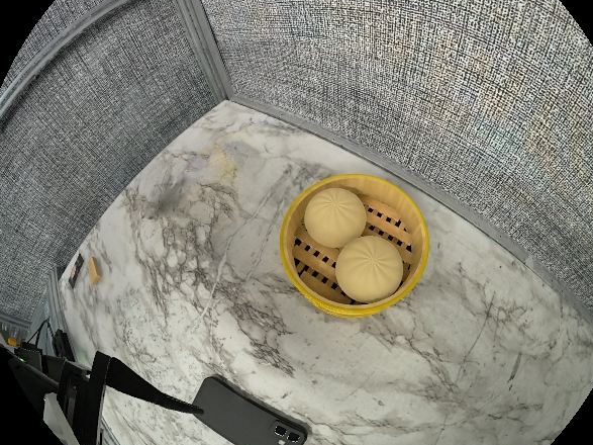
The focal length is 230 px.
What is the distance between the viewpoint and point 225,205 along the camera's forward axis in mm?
367

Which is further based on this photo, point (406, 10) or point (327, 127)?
point (327, 127)

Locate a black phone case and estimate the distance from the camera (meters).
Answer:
[232, 413], 0.210 meters

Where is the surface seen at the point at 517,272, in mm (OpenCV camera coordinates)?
(332, 79, 224)

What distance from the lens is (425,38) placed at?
18.1 cm

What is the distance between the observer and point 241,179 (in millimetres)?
388

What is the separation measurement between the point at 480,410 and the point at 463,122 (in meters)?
0.390

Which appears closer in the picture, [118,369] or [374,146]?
[118,369]

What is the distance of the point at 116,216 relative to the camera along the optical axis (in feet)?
1.366

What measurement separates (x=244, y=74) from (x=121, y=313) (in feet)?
1.950

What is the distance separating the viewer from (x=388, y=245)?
0.708 ft

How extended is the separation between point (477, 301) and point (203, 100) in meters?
0.767

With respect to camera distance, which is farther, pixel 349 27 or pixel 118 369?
pixel 349 27

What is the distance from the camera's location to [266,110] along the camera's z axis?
1.625ft

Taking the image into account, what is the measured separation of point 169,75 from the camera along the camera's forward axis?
0.439m

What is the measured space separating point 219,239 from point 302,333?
0.185 meters

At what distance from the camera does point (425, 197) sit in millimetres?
312

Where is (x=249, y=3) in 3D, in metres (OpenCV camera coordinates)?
(-0.097, -0.410, 0.286)
